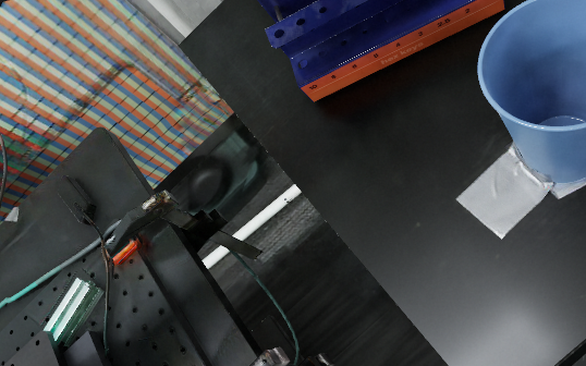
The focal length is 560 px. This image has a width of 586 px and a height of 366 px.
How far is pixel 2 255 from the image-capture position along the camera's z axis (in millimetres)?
749

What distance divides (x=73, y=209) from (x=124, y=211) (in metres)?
0.069

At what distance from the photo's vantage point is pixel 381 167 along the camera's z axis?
491mm

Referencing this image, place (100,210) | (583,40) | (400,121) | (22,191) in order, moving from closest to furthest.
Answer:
(583,40) < (400,121) < (100,210) < (22,191)

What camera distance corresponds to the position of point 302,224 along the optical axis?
161.2 cm

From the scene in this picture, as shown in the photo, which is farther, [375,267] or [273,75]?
[273,75]

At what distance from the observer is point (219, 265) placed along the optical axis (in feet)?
5.518

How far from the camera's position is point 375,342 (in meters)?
1.410

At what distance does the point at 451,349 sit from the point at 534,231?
0.107 metres

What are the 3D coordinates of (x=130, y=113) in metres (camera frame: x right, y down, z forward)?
(-0.435, -0.185, 1.498)

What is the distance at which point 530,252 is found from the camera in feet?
1.365

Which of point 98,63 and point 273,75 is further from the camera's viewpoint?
point 98,63

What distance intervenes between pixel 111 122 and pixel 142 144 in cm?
13.3

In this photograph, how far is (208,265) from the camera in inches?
65.49

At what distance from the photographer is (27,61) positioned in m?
1.240

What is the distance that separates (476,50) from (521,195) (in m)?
0.139

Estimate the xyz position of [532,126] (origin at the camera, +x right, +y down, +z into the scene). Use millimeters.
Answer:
(132, -31, 311)
